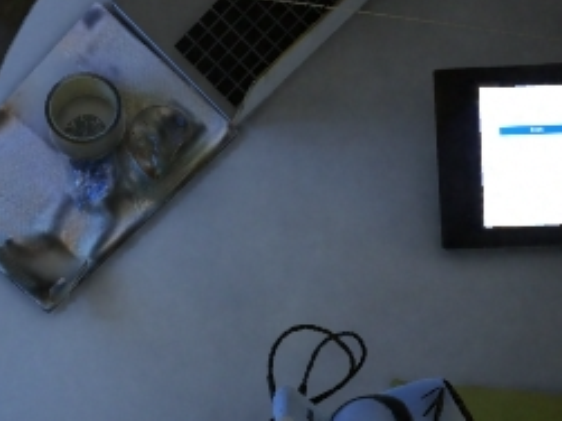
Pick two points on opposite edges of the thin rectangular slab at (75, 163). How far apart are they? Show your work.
True span ≈ 21.3 cm
Edge pixels: (6, 99), (143, 225)
Span in the image = √((143 - 6)² + (225 - 99)²) = 186 px
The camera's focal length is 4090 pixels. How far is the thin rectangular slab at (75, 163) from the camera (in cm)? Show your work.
Distance = focal length · true span / span in the image = 4090 · 21.3 / 186 = 468.4 cm
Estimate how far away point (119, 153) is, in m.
4.511
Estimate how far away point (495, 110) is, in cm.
440.1
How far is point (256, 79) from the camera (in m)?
4.316
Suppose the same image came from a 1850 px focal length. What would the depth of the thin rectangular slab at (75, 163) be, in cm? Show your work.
Distance = focal length · true span / span in the image = 1850 · 21.3 / 186 = 211.9 cm
